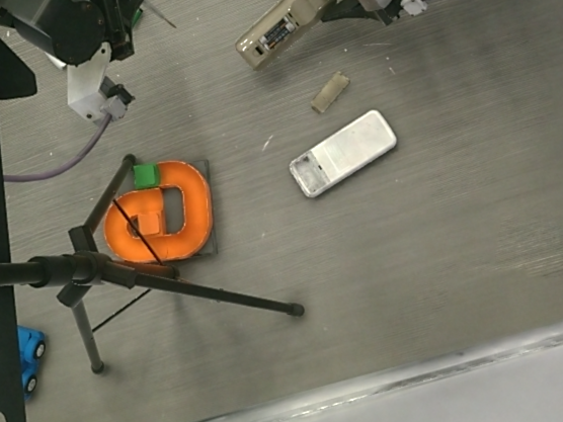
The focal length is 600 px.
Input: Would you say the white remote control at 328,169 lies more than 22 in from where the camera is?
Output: Yes
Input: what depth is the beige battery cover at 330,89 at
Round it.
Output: 32 in
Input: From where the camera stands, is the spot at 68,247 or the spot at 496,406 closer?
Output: The spot at 496,406
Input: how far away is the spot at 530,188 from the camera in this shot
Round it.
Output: 30 in
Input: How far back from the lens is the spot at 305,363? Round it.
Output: 30 in
